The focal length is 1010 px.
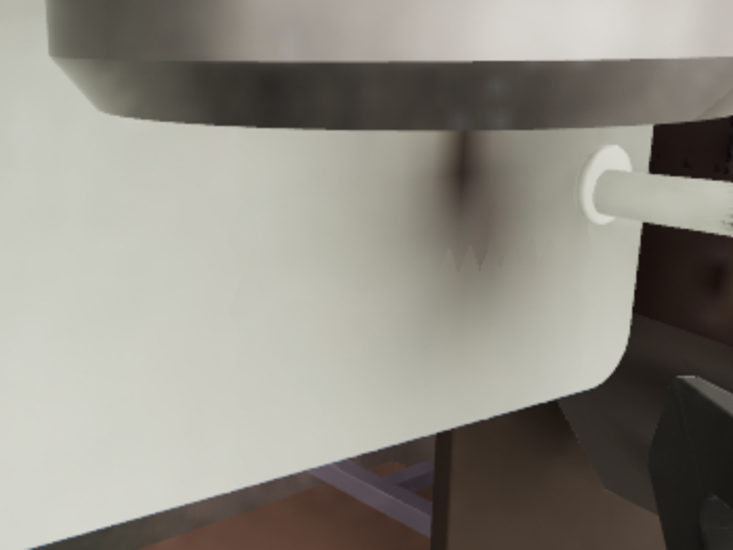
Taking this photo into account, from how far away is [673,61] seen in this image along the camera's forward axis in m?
0.089

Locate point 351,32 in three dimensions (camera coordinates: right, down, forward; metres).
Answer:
(-0.001, -0.020, 0.083)

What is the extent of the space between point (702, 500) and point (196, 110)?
7.0cm

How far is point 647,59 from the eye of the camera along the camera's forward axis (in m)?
0.088

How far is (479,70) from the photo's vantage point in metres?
0.085

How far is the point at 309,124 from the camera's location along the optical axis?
3.56 inches

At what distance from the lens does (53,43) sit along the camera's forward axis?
4.17 inches

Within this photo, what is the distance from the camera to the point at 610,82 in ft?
0.290

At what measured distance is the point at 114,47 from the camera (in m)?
0.094

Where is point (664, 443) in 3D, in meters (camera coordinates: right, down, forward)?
(0.036, 0.021, 0.125)

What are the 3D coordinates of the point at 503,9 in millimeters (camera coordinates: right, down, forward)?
(11, -21, 83)

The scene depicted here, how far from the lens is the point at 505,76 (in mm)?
85

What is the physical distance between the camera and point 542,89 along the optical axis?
0.087 m
